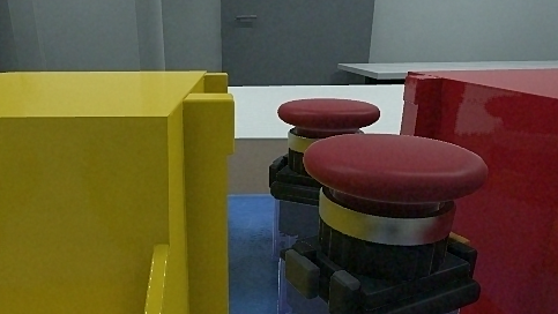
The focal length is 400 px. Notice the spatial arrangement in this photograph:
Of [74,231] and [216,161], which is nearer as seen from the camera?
[74,231]

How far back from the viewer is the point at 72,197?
1.93 inches

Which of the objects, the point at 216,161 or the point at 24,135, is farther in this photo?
the point at 216,161

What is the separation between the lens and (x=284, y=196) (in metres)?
0.163

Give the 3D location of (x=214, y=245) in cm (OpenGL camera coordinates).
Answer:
(-1.4, -1.8, -7.8)

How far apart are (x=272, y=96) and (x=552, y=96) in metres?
0.828

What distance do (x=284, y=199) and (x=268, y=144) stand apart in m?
0.351

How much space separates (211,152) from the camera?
73mm

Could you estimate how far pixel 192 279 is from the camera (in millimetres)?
79

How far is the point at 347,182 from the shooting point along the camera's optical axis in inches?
3.33

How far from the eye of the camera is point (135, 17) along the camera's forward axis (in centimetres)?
171.5

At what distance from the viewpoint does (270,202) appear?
0.237m

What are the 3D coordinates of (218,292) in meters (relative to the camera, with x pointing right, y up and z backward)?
(-0.013, -0.028, -0.080)

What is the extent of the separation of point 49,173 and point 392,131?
1.869 feet

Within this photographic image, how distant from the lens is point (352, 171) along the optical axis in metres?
0.085
